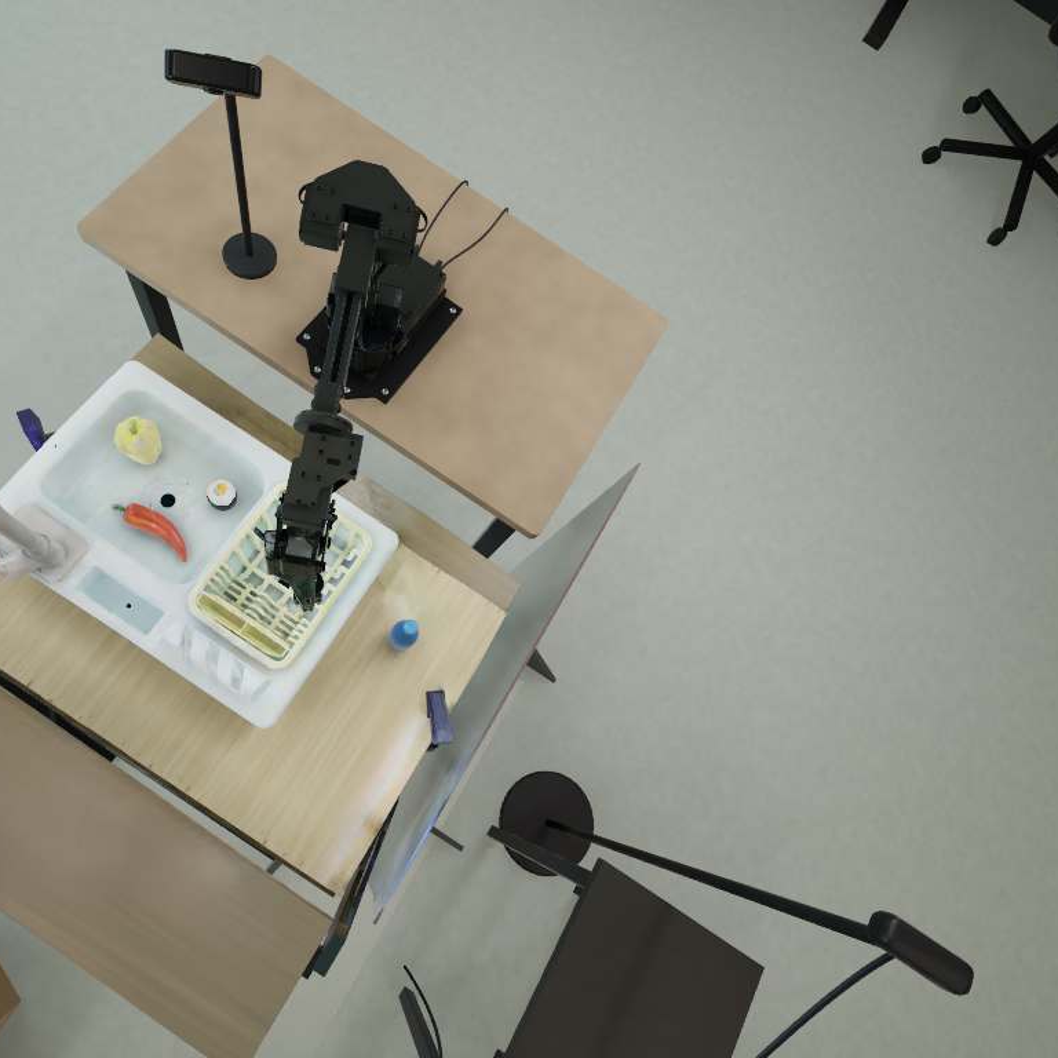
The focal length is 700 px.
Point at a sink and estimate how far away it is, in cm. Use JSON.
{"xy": [117, 562], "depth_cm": 75.3}
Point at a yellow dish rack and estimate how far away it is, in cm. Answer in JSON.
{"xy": [227, 615], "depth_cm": 78.9}
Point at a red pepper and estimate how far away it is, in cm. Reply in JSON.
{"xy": [157, 528], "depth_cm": 80.8}
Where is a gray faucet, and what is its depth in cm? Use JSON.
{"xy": [33, 543], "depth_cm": 66.9}
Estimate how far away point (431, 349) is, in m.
1.02
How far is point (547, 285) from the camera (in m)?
1.09
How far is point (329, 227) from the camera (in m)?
0.60
